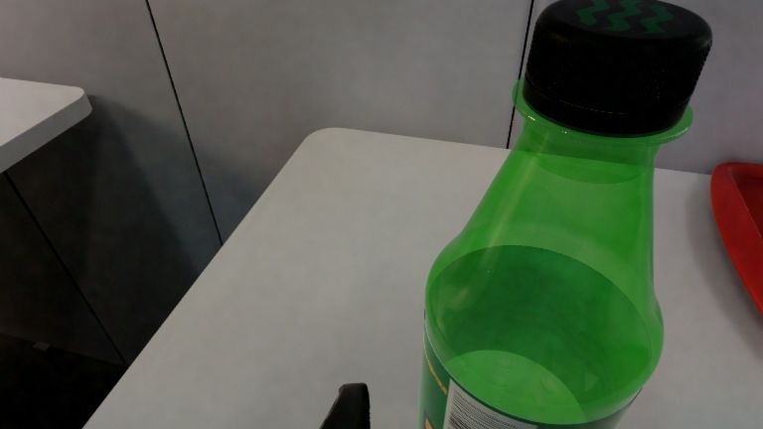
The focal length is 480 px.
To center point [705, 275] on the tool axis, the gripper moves 20.4 cm to the right and 5.7 cm down.
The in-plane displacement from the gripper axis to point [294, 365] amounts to 9.7 cm to the left and 9.4 cm down.
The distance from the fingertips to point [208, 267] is 31.6 cm.
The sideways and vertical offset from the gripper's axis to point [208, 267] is 17.6 cm to the left and 5.6 cm down.
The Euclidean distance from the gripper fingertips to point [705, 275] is 31.4 cm.
